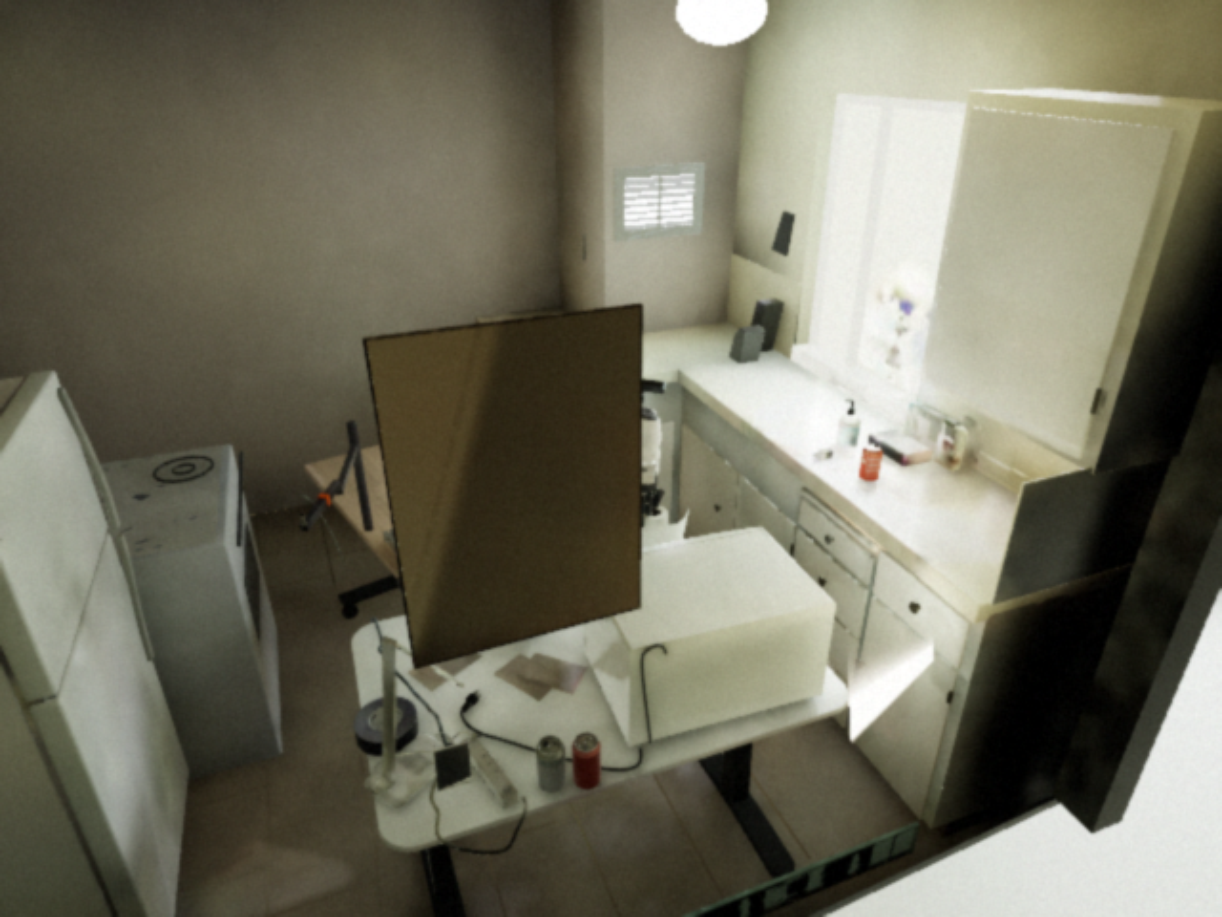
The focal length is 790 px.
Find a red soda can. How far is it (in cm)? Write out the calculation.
Pixel: (581, 759)
Endpoints: (586, 732), (586, 789)
Size in the image = 789 - 732 = 57 px
Real size ≈ 12.8 cm
Depth = focal length * real size / size in the image = 790 * 12.8 / 57 = 177.4 cm
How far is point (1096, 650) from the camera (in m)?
2.392
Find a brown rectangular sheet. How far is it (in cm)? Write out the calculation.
Pixel: (543, 671)
Endpoints: (527, 664), (580, 681)
Size in the image = sqrt((580 - 527)^2 + (681 - 664)^2) = 56 px
Real size ≈ 15.6 cm
Depth = focal length * real size / size in the image = 790 * 15.6 / 56 = 220.1 cm
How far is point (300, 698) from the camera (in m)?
3.113
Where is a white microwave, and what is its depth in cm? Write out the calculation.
Pixel: (776, 614)
Endpoints: (588, 660), (828, 595)
Size in the image = sqrt((828 - 588)^2 + (660 - 595)^2) = 249 px
Real size ≈ 64.5 cm
Depth = focal length * real size / size in the image = 790 * 64.5 / 249 = 204.6 cm
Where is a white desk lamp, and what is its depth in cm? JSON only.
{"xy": [401, 788], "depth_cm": 180.8}
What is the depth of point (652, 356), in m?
3.807
